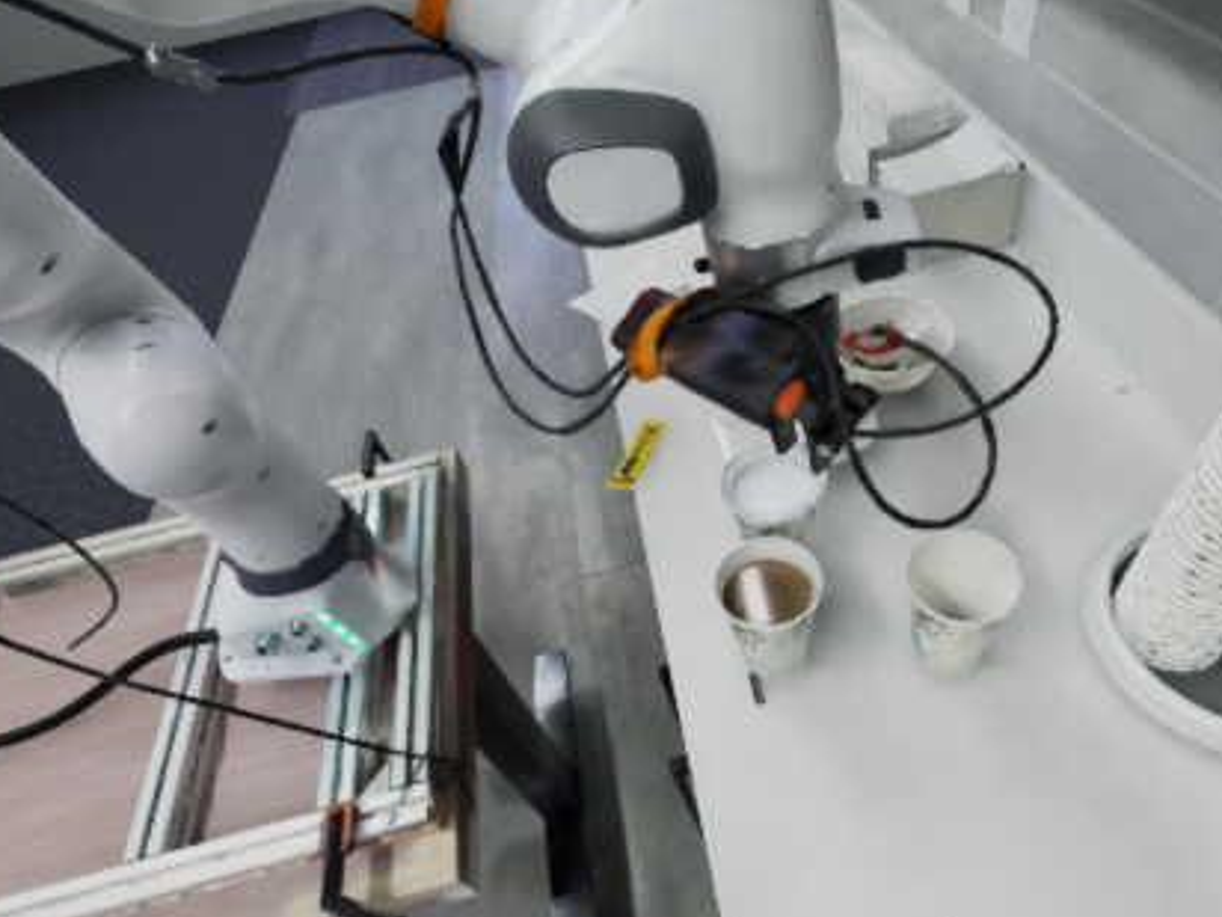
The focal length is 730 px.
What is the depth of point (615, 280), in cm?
108.9
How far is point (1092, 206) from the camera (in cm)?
87.1
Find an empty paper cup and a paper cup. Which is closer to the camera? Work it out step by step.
Empty paper cup: at (950, 627), depth ~ 55.7 cm
Paper cup: at (754, 571), depth ~ 62.3 cm
Compare the depths: 55.7 < 62.3
Closer: empty paper cup
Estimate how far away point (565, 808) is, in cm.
128.3
